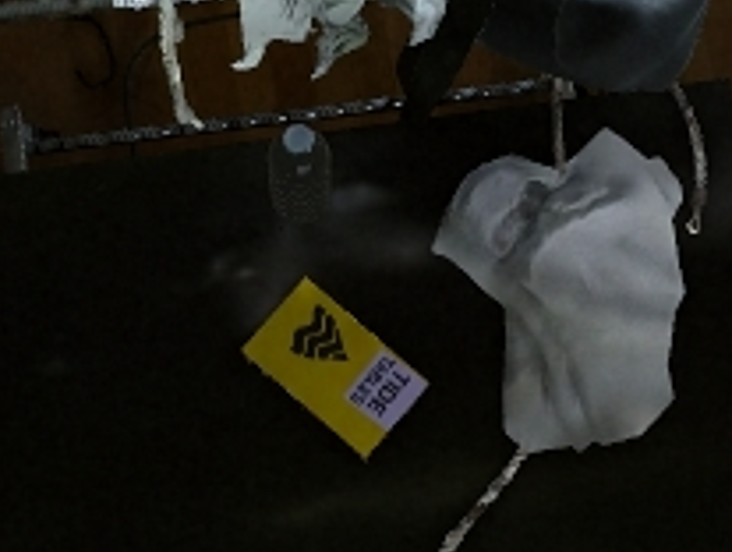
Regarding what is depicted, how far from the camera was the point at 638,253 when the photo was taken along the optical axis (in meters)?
2.233

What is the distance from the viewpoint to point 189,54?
2.793 metres

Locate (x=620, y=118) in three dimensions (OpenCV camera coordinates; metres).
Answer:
(0.281, -0.174, 2.308)

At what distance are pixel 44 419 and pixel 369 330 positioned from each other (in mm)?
356

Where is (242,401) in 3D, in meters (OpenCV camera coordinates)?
(-0.131, 0.133, 2.214)

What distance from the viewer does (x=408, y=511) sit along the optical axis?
7.179 feet

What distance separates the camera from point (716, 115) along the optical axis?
2312 millimetres

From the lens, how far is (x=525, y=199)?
7.291 feet

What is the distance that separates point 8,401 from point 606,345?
63.2cm

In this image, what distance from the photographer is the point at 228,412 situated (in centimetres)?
221.0

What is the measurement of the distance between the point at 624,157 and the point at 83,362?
0.626 metres

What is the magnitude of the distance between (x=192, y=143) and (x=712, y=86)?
756 mm

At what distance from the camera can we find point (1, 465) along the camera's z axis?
218.9 cm

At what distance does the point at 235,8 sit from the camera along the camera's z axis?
2.812m
